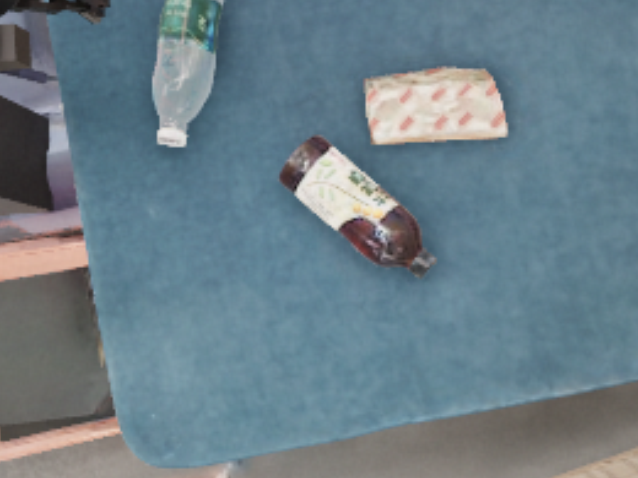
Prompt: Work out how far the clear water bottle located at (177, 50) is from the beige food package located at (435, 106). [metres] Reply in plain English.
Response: The straight-line distance between the clear water bottle located at (177, 50) and the beige food package located at (435, 106) is 0.285 m.

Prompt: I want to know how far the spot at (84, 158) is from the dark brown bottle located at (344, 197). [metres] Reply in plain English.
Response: A straight line from the spot at (84, 158) to the dark brown bottle located at (344, 197) would be 0.317 m long.

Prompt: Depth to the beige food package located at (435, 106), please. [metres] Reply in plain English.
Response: From the lens, the beige food package located at (435, 106) is about 1.120 m away.

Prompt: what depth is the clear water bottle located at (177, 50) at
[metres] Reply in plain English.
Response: The distance from the camera to the clear water bottle located at (177, 50) comes out to 1.116 m.

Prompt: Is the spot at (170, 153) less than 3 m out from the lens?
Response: yes

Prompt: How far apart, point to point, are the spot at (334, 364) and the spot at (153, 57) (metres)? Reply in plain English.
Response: The real-world distance between the spot at (334, 364) and the spot at (153, 57) is approximately 0.405 m.

